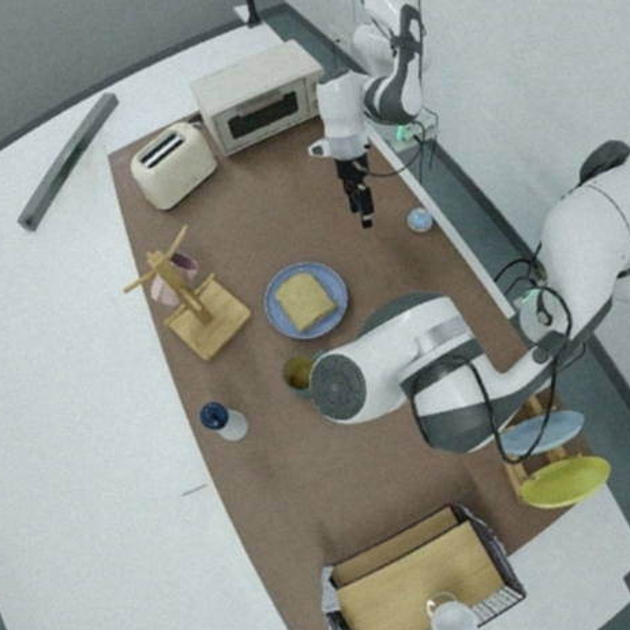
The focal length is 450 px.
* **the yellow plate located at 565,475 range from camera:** 30.5 inches
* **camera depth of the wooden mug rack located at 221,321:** 42.5 inches
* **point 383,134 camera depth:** 54.5 inches
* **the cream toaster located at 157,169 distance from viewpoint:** 43.6 inches
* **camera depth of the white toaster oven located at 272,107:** 46.9 inches
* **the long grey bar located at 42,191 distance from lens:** 50.3 inches
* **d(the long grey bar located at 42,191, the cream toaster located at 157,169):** 20.8 inches
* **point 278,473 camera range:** 37.2 inches
